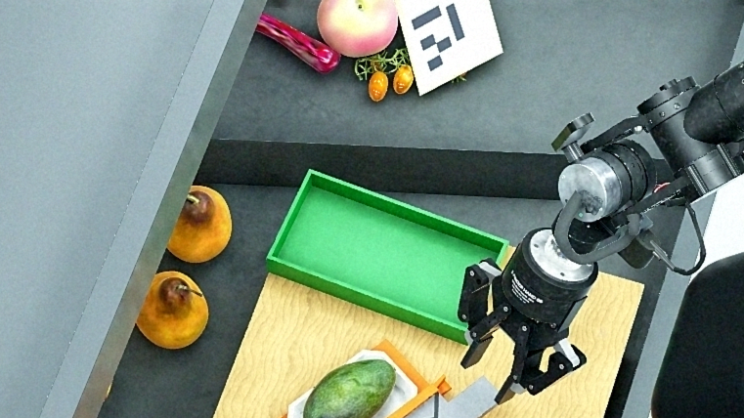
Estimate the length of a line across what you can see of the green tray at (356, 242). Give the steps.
Physical span ≈ 11.3 cm
Edges: (367, 308), (406, 204)
Apparent span = √((406 - 367)² + (308 - 204)²) = 111 px
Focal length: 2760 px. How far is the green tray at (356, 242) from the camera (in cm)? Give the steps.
Depth = focal length × physical span / apparent span = 2760 × 11.3 / 111 = 281.0 cm
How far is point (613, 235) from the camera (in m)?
2.422
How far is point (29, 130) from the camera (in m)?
2.269
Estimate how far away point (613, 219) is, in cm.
236.9
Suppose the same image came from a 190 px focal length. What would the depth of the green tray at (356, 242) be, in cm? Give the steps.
Depth = focal length × physical span / apparent span = 190 × 11.3 / 111 = 19.3 cm
